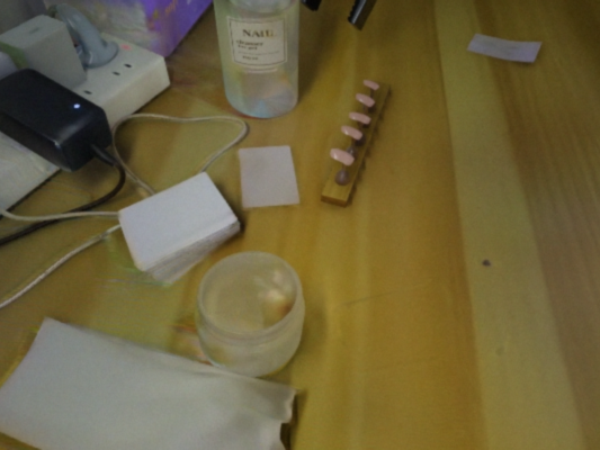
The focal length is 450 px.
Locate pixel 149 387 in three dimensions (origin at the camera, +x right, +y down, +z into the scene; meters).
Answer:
(-0.071, 0.077, 0.214)

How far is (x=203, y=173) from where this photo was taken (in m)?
0.29

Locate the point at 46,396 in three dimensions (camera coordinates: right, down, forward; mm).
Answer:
(-121, 82, 216)

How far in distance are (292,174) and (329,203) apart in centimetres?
3.6

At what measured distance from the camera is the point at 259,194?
307 millimetres

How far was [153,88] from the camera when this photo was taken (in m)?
0.37

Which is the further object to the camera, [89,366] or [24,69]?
[24,69]

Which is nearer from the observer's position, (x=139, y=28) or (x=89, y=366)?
(x=89, y=366)

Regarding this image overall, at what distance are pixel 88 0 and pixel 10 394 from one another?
0.31 metres

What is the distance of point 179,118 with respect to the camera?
1.168 feet

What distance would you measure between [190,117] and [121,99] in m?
0.05

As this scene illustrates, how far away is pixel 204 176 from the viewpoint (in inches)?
11.39

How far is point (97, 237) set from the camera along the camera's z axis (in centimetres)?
28.0

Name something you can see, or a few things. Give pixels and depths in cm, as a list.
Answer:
- black power adapter (37, 128): 26.1 cm
- nail tip stand (345, 178): 30.1 cm
- frosted jar (242, 307): 22.4 cm

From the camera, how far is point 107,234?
0.28 meters

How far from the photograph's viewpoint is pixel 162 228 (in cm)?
26.3

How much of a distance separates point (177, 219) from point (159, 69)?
16.3cm

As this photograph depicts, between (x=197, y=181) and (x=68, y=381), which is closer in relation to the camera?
(x=68, y=381)
